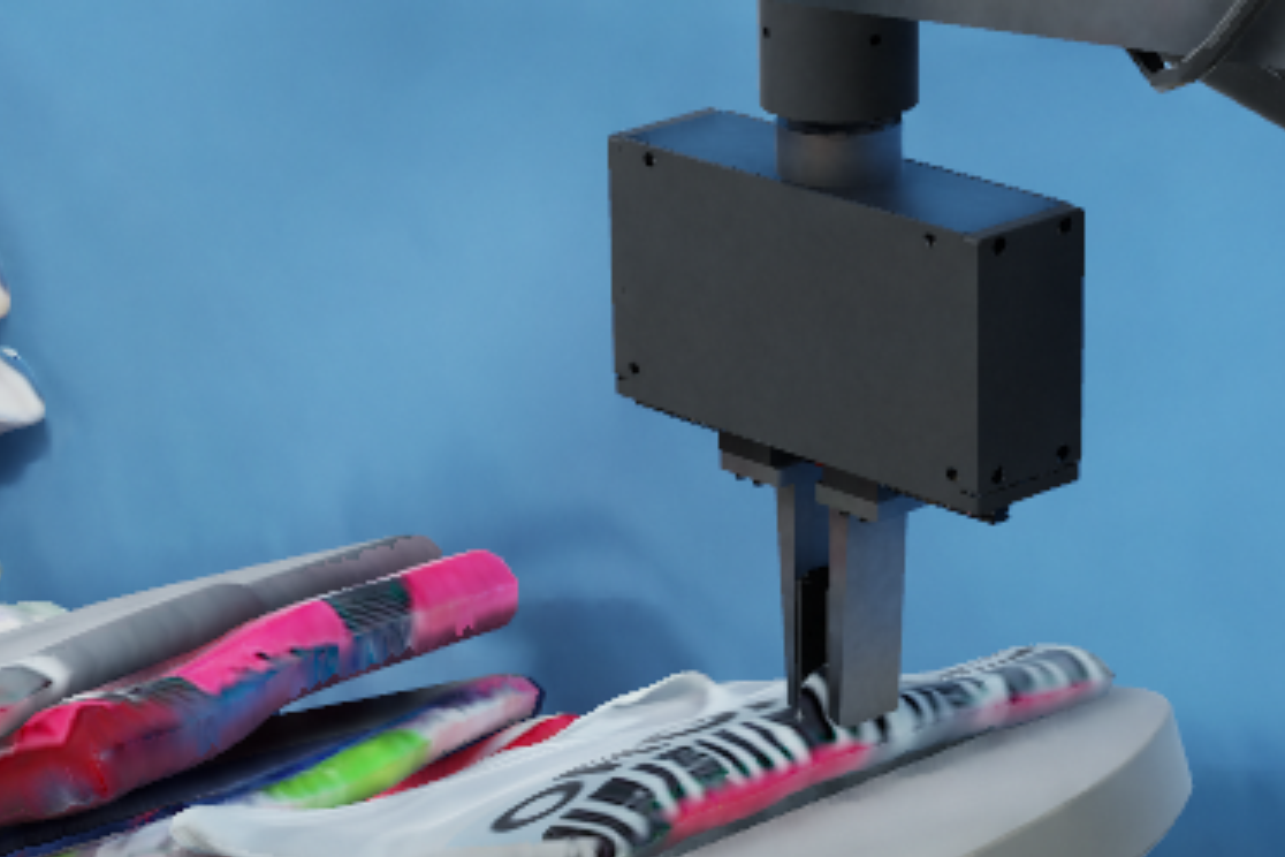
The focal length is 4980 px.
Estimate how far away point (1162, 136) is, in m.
1.691
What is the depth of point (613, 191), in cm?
151.0
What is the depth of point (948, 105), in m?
1.739
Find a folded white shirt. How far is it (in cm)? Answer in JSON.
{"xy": [772, 758], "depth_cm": 149.5}
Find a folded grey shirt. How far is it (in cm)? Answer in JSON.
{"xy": [98, 634], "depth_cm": 170.1}
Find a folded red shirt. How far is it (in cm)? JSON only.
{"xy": [53, 755], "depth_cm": 165.9}
